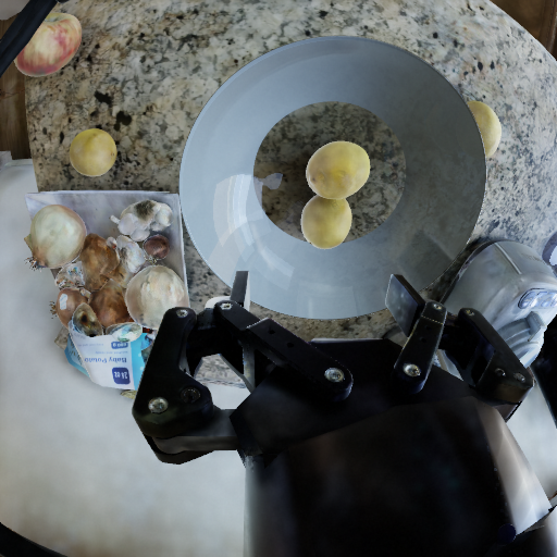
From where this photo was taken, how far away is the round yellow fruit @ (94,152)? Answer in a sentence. The camera sees the round yellow fruit @ (94,152) at a depth of 228 millimeters.
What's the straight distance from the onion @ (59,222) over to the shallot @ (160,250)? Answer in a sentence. The estimated distance from the shallot @ (160,250) to the onion @ (59,222) is 146 millimeters.
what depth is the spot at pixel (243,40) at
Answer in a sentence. Along the camera's viewing axis, the spot at pixel (243,40) is 201 millimeters out.
